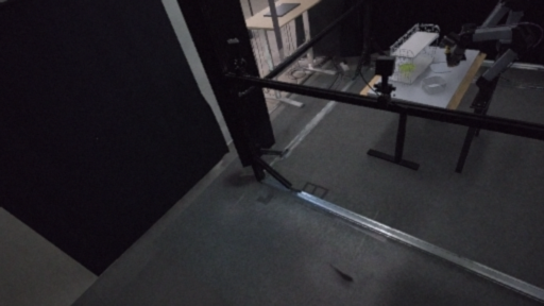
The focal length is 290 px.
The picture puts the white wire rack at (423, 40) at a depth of 6.4 feet.
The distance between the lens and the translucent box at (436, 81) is 6.2 feet.
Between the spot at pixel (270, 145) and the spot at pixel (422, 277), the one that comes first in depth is the spot at pixel (422, 277).
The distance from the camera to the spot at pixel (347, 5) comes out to 10.9 feet.
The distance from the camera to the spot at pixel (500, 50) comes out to 6.1 feet.
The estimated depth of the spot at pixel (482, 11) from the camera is 8.2 feet.
